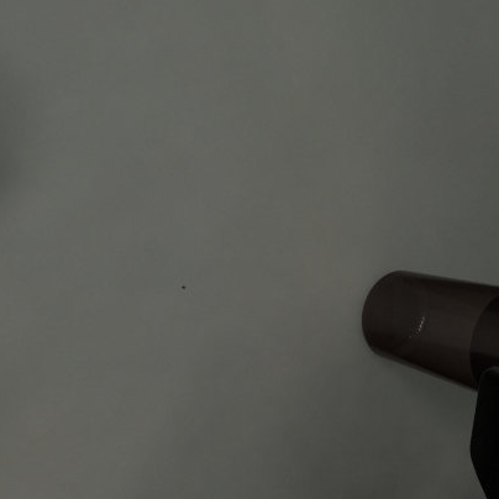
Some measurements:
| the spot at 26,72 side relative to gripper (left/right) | Left. |
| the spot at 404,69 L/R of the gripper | Right. |
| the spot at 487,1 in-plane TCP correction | Right 18.2 cm, then up 11.0 cm. |
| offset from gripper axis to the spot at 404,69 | Right 11.2 cm, then up 6.3 cm. |
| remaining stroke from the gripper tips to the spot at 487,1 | 35.9 cm. |
